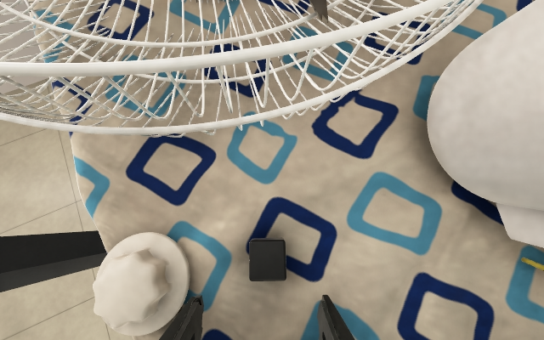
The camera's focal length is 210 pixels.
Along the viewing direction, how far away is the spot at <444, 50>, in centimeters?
roughly 16.2 centimeters
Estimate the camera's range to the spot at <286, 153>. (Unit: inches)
roughly 5.7 inches
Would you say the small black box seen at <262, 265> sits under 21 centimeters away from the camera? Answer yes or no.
yes
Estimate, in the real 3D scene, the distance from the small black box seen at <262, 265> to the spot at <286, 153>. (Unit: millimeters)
roughly 73 millimeters
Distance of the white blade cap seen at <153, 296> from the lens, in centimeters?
roughly 11.1 centimeters
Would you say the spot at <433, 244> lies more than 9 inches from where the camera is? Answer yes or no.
no
